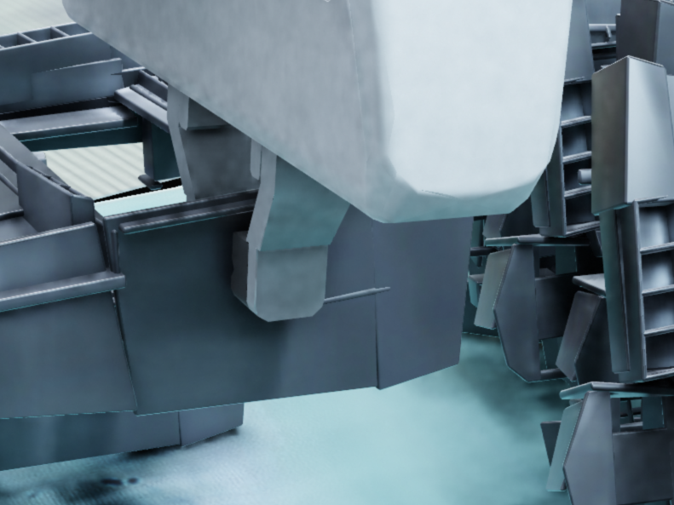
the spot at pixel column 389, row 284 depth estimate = 21 inches
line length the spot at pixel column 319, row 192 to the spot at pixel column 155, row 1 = 3 inches
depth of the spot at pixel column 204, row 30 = 19 inches
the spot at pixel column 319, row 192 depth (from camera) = 19 inches
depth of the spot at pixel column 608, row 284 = 21 inches
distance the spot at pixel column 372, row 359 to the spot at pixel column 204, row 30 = 4 inches
